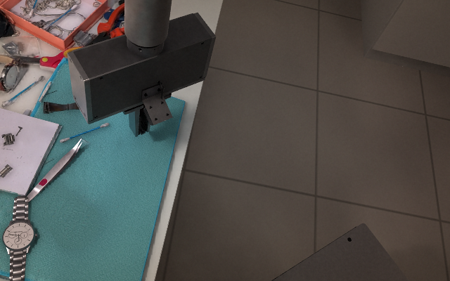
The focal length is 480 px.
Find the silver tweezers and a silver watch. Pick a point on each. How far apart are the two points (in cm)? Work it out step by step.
Silver tweezers: pixel (54, 171), depth ≈ 65.9 cm
Silver watch: pixel (11, 238), depth ≈ 60.2 cm
Difference in the image plane ≈ 8.7 cm
Depth difference = 65.9 - 60.2 = 5.7 cm
Distance = sqrt(difference in the image plane^2 + depth difference^2) = sqrt(8.7^2 + 5.7^2) = 10.4 cm
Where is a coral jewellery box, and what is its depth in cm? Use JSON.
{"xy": [91, 16], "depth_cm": 81.3}
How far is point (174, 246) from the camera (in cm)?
141.6
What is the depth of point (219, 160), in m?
1.599
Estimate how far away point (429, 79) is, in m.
1.996
